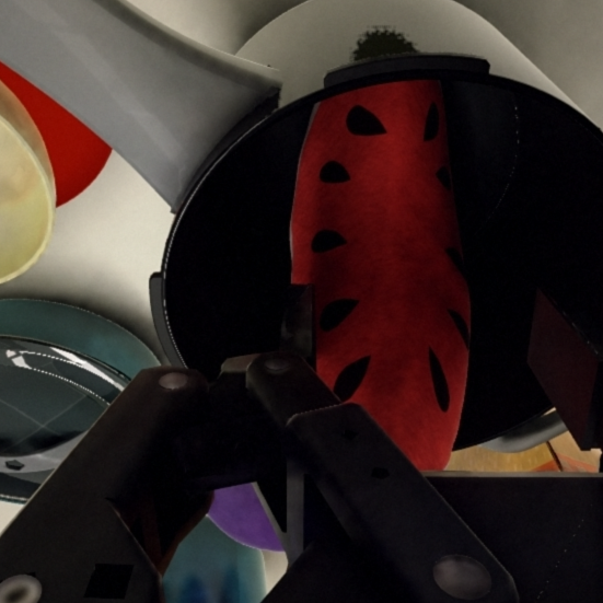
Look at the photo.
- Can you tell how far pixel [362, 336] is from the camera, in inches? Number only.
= 6.6
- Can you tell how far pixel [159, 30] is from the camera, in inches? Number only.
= 5.0
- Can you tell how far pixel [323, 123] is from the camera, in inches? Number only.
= 7.6
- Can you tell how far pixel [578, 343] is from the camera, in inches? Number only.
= 5.5
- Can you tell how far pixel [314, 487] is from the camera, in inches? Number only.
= 4.0
